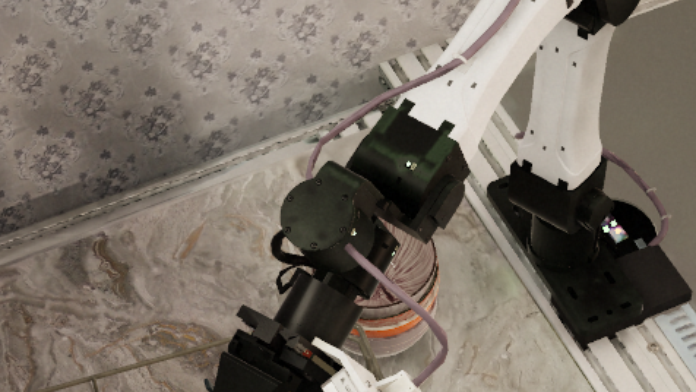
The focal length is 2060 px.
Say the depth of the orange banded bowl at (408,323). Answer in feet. Approx. 6.1 ft.
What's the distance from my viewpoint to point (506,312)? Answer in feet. Approx. 6.5 ft.
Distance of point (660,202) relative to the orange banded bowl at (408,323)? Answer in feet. Approx. 1.0 ft.
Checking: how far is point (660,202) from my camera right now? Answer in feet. Approx. 6.6 ft.
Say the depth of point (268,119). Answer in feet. Approx. 7.1 ft.
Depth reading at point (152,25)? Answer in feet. Approx. 6.6 ft.
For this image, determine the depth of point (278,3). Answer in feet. Approx. 6.8 ft.
